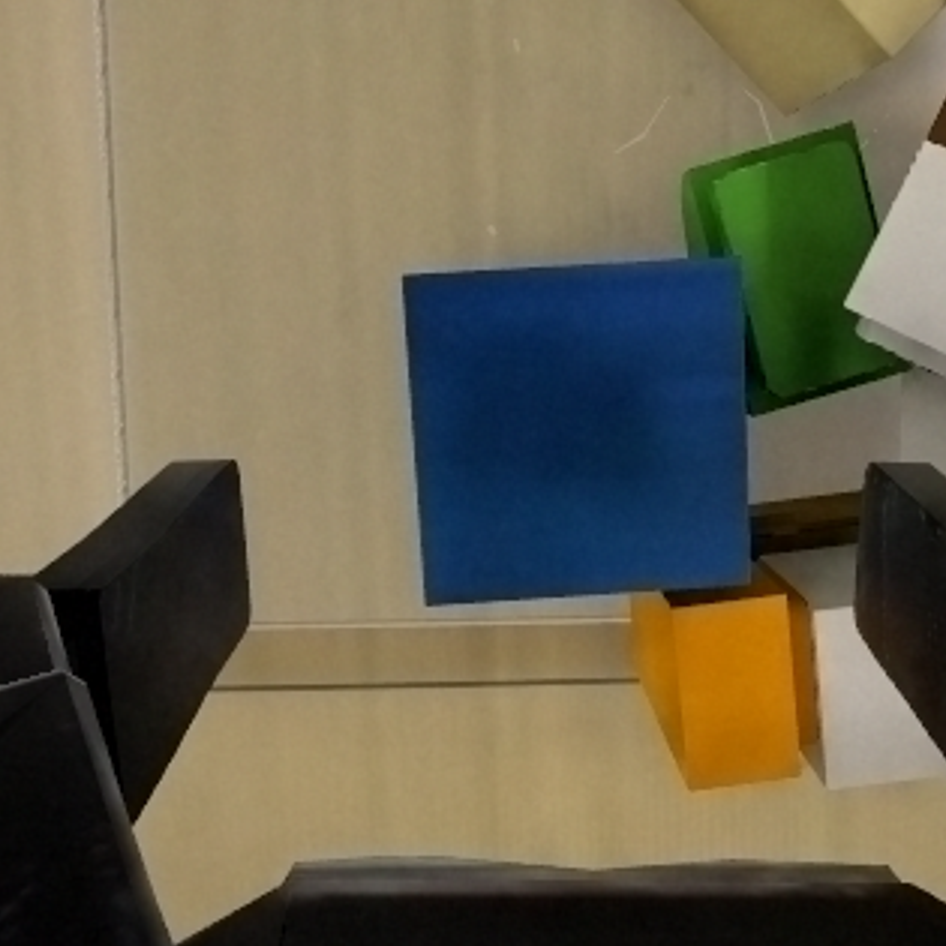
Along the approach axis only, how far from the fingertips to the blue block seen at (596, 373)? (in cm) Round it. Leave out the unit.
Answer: 3
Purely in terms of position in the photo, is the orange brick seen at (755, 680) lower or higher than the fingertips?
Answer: lower
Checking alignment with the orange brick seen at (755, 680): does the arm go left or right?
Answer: right
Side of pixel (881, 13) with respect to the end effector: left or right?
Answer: right
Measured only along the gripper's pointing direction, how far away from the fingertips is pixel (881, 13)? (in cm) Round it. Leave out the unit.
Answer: 3
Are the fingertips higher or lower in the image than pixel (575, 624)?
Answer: higher
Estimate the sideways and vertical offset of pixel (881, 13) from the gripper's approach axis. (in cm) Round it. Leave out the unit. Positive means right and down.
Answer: [5, -7]
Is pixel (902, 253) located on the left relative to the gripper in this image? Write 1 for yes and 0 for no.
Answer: 0
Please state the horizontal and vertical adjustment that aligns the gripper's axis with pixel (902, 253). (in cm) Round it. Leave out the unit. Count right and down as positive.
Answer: [6, -3]
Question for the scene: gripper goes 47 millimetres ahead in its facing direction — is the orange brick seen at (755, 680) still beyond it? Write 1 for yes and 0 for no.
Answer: 0
